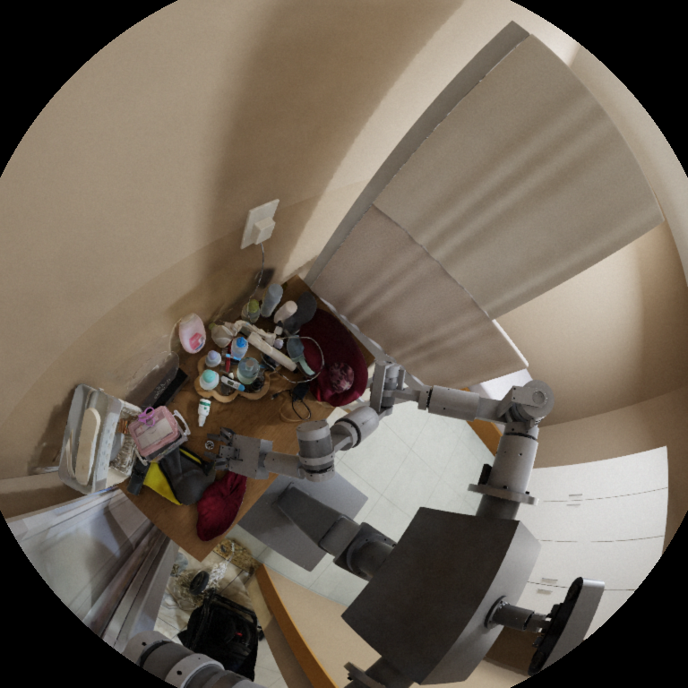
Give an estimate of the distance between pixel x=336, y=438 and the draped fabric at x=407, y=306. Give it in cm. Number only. 46.5
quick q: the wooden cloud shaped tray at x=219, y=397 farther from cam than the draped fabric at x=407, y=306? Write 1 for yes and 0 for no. 0
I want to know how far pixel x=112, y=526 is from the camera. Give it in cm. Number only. 43.7
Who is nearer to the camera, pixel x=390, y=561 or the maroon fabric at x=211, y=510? pixel x=390, y=561
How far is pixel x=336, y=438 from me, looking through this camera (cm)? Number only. 50.3
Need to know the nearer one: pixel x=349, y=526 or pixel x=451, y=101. pixel x=451, y=101
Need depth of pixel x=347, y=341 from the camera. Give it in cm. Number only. 89.2
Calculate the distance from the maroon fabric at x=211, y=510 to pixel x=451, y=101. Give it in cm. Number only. 108.9
